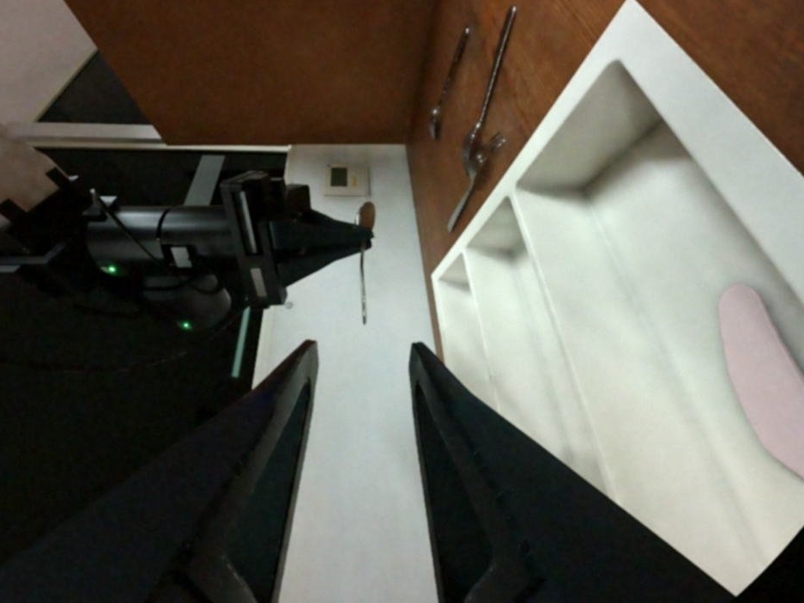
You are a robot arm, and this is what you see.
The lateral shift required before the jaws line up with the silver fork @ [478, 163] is 0.15 meters to the right.
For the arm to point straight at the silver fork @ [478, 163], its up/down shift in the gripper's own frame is 0.04 meters up.
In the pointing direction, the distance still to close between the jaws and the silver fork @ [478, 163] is 0.29 meters.
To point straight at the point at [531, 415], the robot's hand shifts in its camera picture down.
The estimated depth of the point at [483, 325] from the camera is 0.27 meters.
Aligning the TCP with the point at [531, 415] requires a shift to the right.
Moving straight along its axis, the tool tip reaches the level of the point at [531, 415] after 0.07 meters.
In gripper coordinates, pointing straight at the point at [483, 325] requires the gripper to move down.
